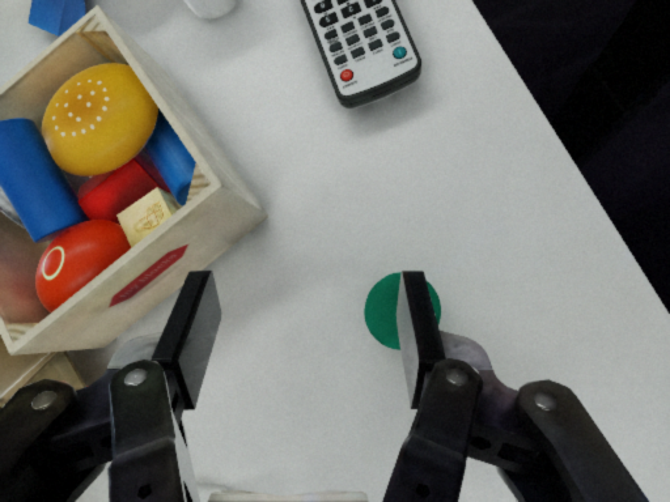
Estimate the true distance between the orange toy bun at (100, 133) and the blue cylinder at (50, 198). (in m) 0.043
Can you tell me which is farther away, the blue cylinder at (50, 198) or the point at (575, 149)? point at (575, 149)
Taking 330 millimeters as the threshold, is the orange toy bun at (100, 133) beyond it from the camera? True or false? false
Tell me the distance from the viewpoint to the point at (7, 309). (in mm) 216
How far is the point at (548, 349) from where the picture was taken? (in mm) 216
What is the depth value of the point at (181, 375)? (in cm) 11.0
